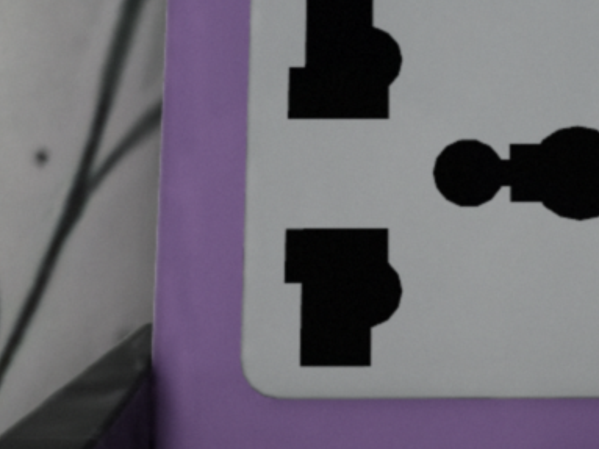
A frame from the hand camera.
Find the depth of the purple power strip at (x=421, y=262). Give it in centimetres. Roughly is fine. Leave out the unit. 10
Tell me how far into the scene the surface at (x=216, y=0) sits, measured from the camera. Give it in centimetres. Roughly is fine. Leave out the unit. 10
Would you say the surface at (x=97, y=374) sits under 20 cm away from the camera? yes
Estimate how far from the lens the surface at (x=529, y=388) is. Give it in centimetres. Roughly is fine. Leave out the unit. 9
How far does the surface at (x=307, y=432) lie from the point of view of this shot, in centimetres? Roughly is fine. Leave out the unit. 10
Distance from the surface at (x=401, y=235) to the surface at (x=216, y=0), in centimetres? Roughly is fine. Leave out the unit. 2
